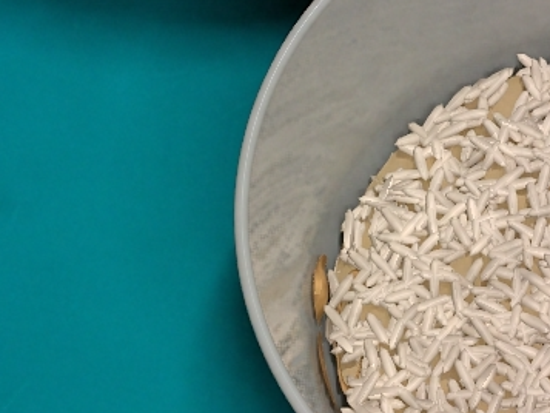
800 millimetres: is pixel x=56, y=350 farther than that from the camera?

No

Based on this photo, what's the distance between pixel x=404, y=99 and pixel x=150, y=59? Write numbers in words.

Forty-seven millimetres

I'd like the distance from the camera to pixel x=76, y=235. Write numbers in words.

Five hundred ninety millimetres

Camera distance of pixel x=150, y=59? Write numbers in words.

Six hundred four millimetres

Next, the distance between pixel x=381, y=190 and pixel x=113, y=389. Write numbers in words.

Fifty-four millimetres

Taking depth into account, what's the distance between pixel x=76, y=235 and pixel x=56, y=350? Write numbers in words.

Twenty-one millimetres

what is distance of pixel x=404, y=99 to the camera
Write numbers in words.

Five hundred eighty-three millimetres

